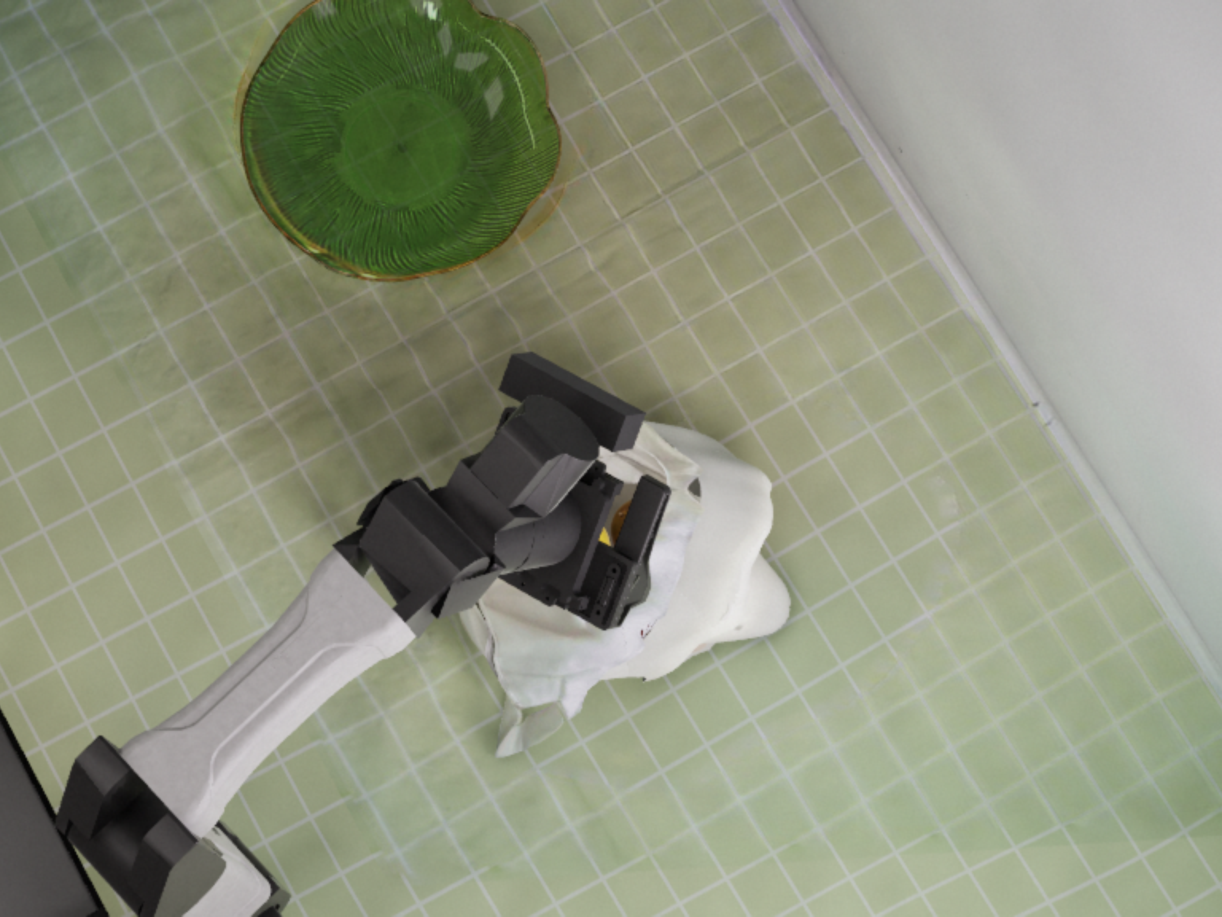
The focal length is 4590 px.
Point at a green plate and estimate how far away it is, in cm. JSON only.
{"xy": [368, 153], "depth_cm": 334.5}
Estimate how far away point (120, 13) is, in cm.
339.1
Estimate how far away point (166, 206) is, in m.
3.345
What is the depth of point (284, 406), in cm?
329.5
